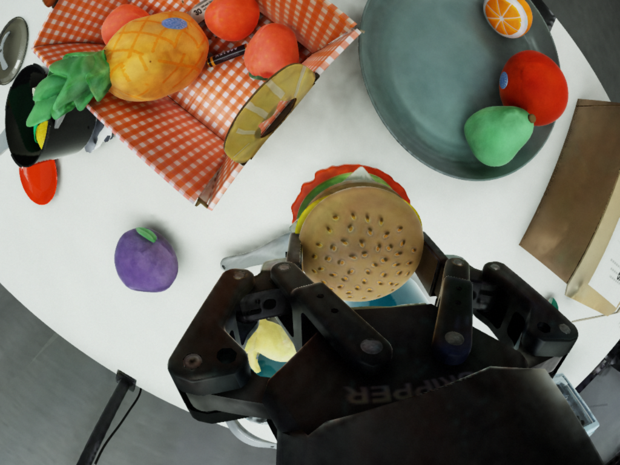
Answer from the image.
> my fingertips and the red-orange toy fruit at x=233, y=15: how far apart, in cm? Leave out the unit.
21.2
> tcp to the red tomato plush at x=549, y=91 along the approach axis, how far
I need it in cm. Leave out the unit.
6.6
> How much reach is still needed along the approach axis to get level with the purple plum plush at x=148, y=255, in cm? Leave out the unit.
10.1
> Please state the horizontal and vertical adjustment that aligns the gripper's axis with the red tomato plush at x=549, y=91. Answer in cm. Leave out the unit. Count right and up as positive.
[19.9, 12.2]
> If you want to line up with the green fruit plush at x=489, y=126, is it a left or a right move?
right
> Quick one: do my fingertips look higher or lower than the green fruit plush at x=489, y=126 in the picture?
lower
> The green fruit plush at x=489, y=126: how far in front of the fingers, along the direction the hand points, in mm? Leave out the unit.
94
